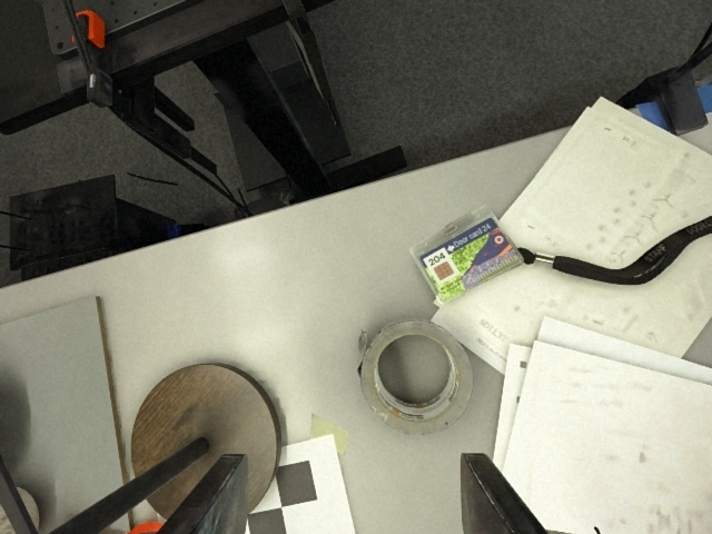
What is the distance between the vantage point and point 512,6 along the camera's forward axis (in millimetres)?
1158

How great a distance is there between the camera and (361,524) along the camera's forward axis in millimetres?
335

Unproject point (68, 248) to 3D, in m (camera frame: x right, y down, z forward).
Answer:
(-0.699, -0.045, 0.791)

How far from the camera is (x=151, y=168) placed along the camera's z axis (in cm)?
127.4

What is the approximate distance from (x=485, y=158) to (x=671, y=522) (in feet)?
1.264

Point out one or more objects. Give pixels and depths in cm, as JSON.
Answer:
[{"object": "paper sheets", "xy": [668, 179], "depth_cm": 33.2}, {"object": "black lanyard ribbon", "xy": [584, 274], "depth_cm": 32.4}, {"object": "paper sheet", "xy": [508, 406], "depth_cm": 32.5}]

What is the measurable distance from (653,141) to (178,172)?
1373 mm

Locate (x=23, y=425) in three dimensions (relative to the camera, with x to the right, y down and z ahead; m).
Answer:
(-0.399, 0.190, 0.391)

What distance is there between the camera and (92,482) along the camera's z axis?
371 mm

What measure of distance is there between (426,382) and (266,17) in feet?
1.442

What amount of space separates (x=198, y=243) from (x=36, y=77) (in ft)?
0.912

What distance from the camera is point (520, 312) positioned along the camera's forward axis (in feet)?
1.106

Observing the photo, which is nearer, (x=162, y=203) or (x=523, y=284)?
(x=523, y=284)

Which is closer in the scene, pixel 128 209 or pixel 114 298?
pixel 114 298

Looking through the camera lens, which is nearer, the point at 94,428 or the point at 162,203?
the point at 94,428

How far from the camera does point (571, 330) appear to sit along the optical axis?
0.326m

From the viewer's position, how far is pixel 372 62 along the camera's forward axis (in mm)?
1204

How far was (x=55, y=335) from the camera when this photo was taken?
400mm
